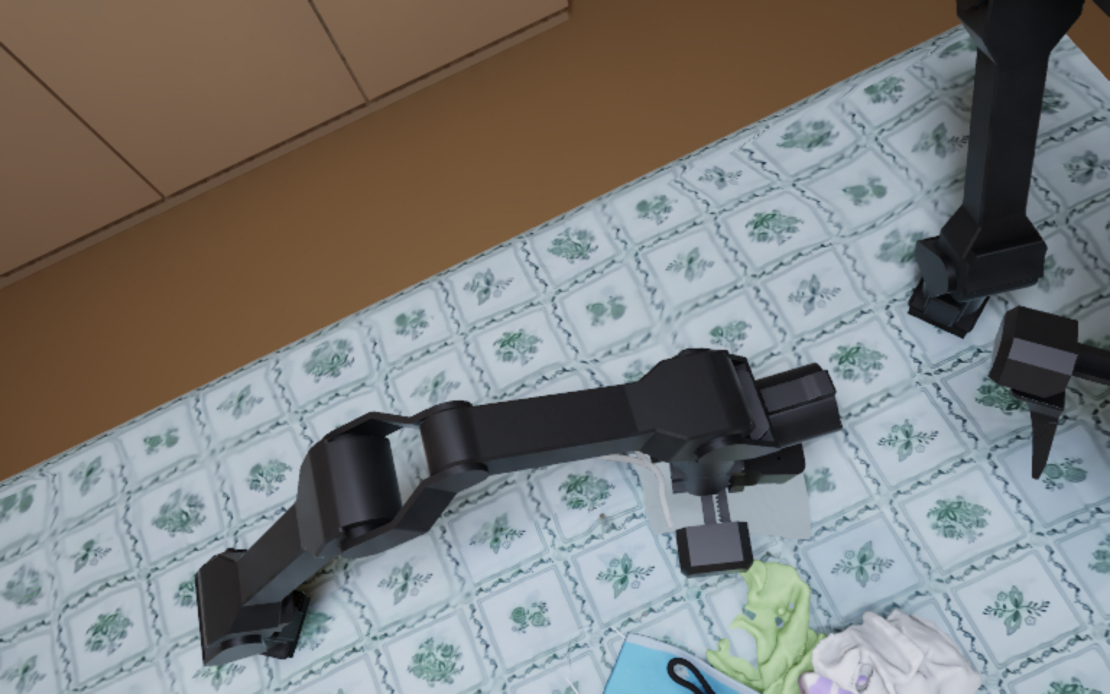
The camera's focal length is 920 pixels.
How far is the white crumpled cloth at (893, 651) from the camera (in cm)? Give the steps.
True size: about 12.2 cm
Edges: (812, 651), (961, 651)
Size in the image = 961 - 812 = 149 px
Depth = focal length * true size / size in the image = 920 * 12.2 / 149 = 75.3 cm
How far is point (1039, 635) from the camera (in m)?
0.80
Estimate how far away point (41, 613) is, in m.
0.96
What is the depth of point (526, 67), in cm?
188.2
